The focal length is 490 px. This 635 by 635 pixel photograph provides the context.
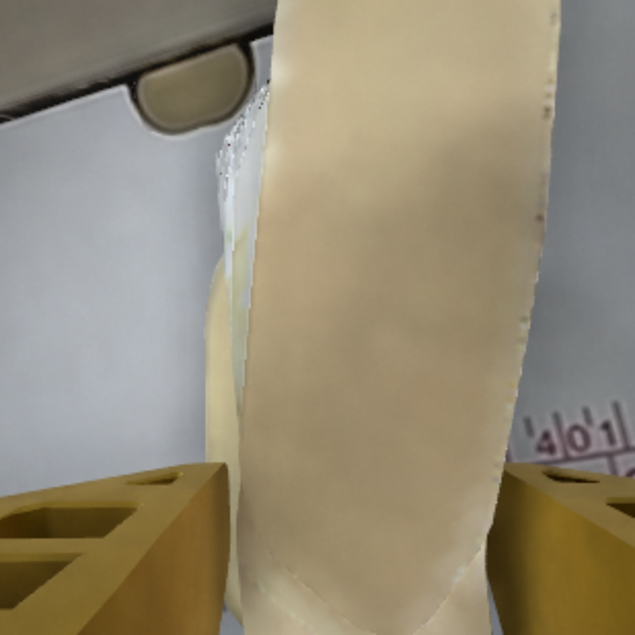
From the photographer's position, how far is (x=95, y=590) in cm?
3.0

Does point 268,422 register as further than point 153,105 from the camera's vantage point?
No

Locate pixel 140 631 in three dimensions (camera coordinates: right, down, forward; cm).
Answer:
(-1.1, 2.0, 3.5)

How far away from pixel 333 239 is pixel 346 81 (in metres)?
0.019

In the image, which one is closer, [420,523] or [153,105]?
[420,523]

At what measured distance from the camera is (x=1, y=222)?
105mm

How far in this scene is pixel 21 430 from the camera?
0.358ft

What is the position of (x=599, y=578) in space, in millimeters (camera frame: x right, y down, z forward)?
(22, 20, 41)

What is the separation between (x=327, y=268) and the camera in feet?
0.185

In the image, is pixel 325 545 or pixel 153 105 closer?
pixel 325 545

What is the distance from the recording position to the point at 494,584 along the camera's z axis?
0.068m

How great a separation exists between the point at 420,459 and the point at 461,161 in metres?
0.033

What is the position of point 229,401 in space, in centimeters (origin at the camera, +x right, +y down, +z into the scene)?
(-1.6, 1.5, 9.4)

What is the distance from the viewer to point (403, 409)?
0.056 m

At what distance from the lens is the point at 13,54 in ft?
0.317

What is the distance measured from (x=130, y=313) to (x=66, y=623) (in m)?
0.082

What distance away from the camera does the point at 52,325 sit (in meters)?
0.105

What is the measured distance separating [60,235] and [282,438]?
0.073 meters

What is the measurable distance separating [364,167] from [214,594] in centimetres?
5.3

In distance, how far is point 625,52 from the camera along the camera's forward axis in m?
0.080
